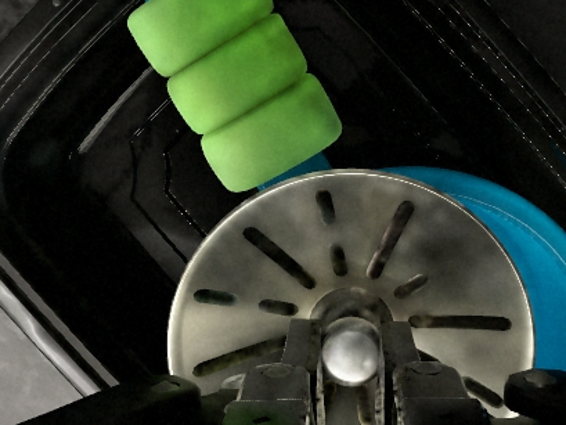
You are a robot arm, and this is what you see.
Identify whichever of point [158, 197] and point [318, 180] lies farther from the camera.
point [158, 197]
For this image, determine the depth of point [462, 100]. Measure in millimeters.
245 mm
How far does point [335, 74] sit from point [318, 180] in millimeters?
99 mm
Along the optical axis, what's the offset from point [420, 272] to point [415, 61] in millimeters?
66 mm
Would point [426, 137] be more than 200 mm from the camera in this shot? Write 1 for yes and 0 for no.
1
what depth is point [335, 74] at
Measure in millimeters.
265 mm
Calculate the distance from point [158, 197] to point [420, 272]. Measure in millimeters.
115 mm
